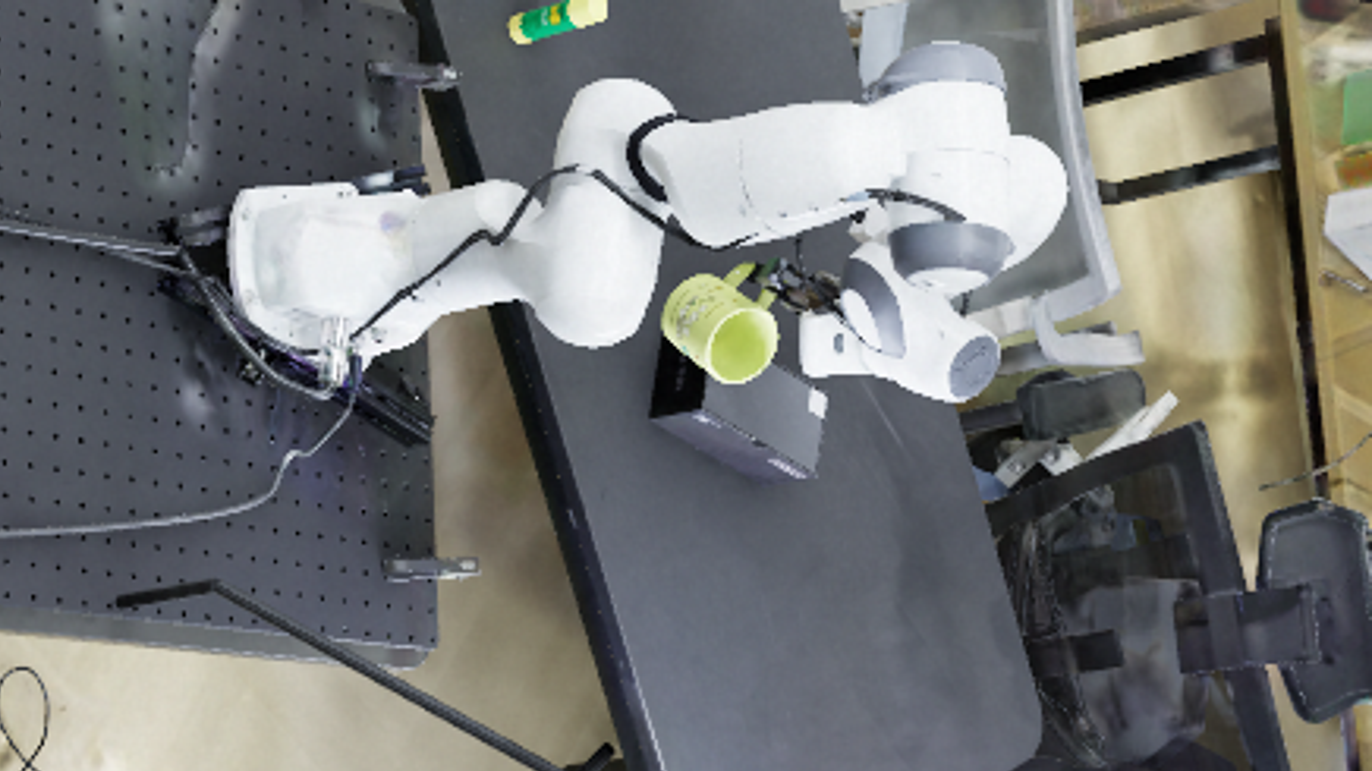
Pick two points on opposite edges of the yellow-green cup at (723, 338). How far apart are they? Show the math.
Actual size ≈ 11.9 cm
Edges: (709, 274), (734, 383)
Apparent size = √((734 − 709)² + (383 − 274)²) = 112 px
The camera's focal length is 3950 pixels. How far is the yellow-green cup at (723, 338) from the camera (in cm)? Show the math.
Distance from the camera = focal length × actual size / apparent size = 3950 × 11.9 / 112 = 419.7 cm
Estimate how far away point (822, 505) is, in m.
4.45
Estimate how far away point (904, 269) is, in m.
3.42
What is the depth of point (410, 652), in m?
3.89
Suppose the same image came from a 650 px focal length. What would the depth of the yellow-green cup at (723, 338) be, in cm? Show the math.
Distance from the camera = focal length × actual size / apparent size = 650 × 11.9 / 112 = 69.1 cm
